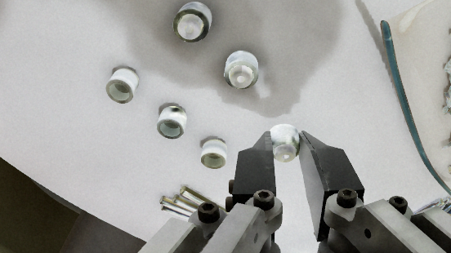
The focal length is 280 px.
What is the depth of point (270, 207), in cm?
6.7
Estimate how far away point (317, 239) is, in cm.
8.5
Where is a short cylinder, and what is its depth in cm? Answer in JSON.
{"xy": [242, 74], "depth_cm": 11.7}
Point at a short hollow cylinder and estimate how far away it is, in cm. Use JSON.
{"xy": [167, 122], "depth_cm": 14.7}
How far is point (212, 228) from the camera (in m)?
0.062
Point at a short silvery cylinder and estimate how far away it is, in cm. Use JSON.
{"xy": [248, 56], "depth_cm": 12.0}
